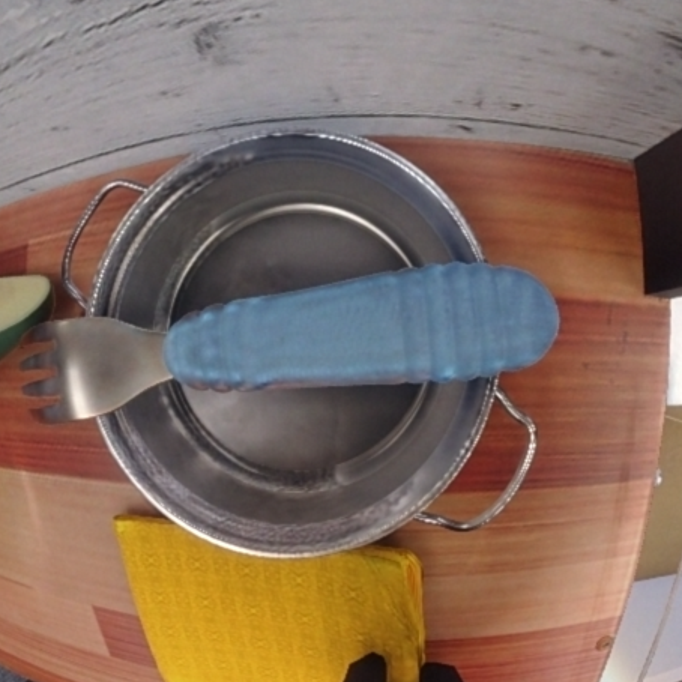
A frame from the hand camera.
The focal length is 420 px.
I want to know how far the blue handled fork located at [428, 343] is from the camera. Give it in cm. 7.7
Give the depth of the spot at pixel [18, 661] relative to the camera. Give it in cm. 13.9
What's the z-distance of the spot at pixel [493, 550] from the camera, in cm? 11.6
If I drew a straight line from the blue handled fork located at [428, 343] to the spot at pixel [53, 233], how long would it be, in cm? 13.9
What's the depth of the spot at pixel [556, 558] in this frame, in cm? 11.4
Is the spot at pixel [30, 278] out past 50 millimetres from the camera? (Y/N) Y
